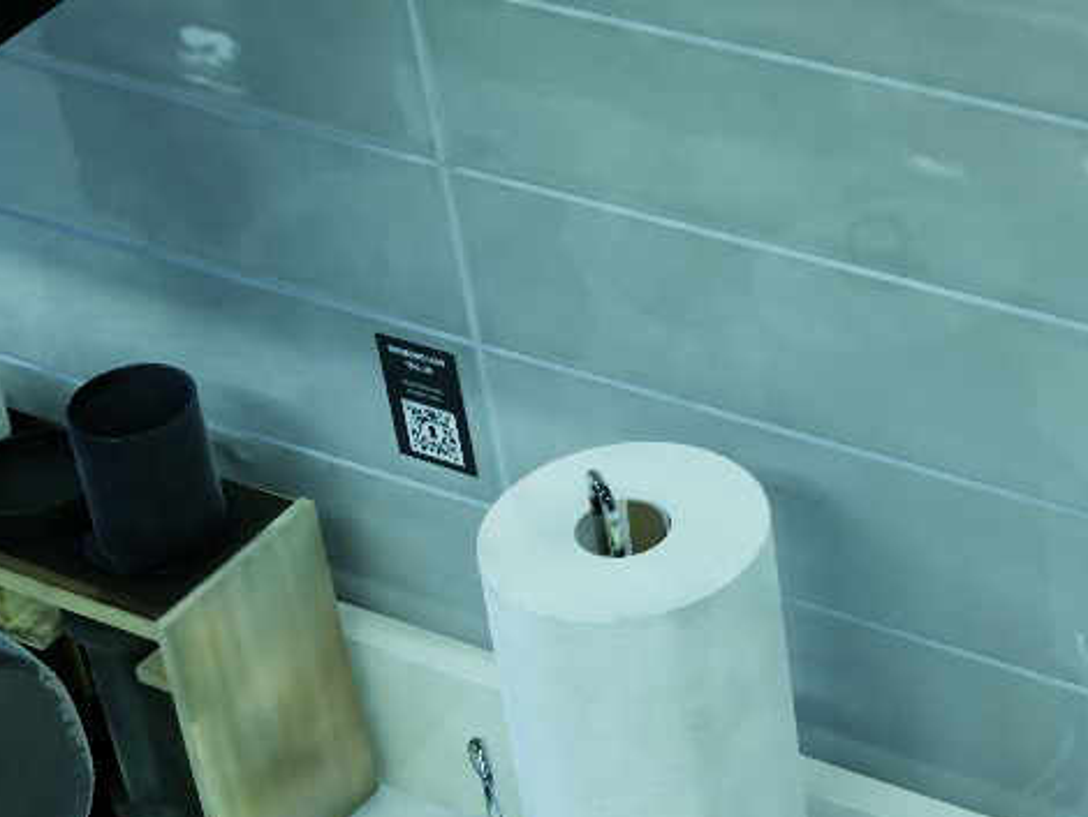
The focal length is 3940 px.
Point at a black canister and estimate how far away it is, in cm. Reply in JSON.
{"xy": [151, 484], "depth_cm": 198.7}
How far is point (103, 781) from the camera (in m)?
2.179
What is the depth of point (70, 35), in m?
1.989
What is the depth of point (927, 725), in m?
1.912
